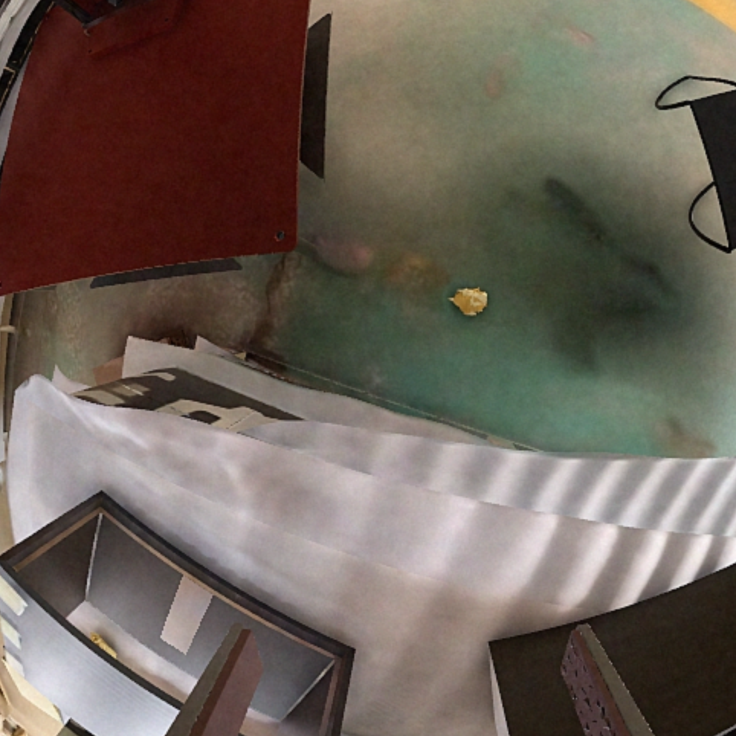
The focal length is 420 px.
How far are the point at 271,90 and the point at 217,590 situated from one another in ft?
1.668

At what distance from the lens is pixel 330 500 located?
0.771 feet

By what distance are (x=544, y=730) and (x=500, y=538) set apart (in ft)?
0.409

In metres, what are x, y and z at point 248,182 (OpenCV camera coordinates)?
(-0.141, -0.210, 0.437)

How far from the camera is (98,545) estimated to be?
259 millimetres

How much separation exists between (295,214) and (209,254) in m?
0.111

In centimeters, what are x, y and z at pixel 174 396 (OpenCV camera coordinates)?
(-19.7, 2.8, 39.7)

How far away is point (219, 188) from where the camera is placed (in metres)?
0.442

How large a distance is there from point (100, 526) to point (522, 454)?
13.67 inches

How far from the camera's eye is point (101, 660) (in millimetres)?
150

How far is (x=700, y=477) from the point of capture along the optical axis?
32.4cm

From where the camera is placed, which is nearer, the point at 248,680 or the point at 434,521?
the point at 248,680

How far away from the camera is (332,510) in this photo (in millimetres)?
237

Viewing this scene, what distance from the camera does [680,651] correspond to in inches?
6.59

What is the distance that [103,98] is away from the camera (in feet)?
1.452

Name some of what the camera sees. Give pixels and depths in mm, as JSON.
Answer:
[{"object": "black folding stand", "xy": [729, 154], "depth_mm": 391}, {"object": "dark grey box", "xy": [300, 672], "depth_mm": 253}]

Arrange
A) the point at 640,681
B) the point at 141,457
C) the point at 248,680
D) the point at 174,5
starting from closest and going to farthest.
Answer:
the point at 248,680, the point at 640,681, the point at 141,457, the point at 174,5

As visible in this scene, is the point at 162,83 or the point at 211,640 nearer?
the point at 211,640
